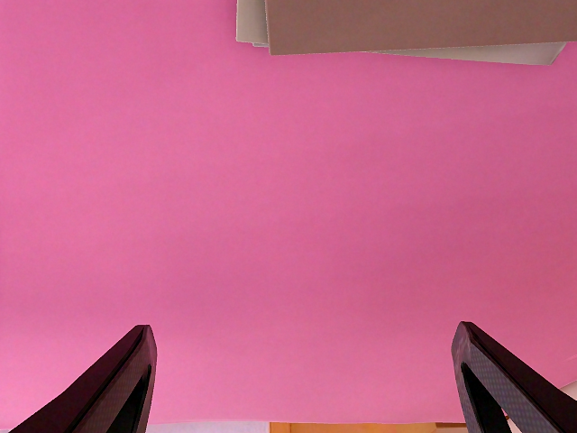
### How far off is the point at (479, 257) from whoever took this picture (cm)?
57.5 centimeters

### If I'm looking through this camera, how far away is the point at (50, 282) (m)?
0.584 meters

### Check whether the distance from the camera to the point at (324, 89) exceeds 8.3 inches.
yes

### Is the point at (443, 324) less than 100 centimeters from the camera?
yes

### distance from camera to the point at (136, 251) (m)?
0.535 meters

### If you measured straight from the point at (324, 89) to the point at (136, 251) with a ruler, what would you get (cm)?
33.3 centimeters

